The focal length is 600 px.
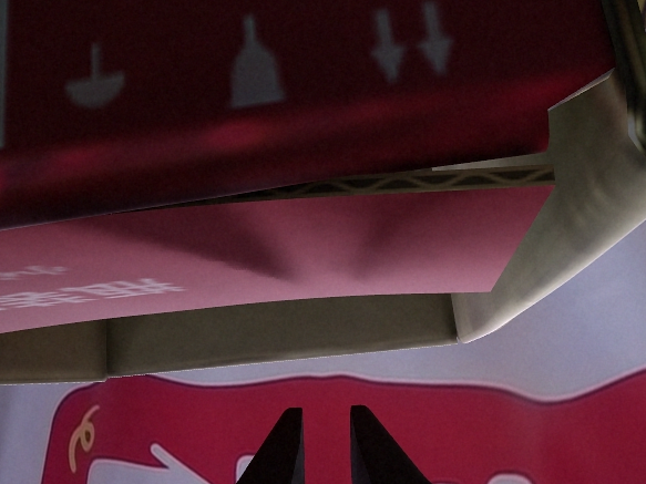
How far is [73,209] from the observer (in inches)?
2.46

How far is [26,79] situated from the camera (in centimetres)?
6.5

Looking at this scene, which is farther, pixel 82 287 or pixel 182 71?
pixel 82 287

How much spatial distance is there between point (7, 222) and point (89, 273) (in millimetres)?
34

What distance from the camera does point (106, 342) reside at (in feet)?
1.194

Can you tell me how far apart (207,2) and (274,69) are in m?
0.011

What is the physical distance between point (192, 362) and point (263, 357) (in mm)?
43

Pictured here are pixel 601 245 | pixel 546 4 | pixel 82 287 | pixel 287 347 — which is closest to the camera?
pixel 546 4

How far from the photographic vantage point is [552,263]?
10.8cm

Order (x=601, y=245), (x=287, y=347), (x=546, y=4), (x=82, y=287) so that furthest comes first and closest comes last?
(x=287, y=347)
(x=82, y=287)
(x=601, y=245)
(x=546, y=4)

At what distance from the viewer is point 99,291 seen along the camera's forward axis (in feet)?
0.380

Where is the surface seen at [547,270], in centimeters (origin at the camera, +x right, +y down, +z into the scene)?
(4.3, 0.5, 11.4)

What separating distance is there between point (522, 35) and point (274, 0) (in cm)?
2.5

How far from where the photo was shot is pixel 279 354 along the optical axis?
344 millimetres

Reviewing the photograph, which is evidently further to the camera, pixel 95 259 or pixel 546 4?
pixel 95 259

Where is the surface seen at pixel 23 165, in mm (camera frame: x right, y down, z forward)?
(-31, -8, 62)

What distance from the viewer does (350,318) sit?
1.111 feet

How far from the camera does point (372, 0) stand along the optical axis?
60mm

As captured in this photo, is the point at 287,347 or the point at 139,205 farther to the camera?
the point at 287,347

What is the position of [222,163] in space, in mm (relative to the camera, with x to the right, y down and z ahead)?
(-10, -8, 59)

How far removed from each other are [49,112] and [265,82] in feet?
0.076

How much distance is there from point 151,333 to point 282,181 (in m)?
0.322

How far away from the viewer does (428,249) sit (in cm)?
8.9
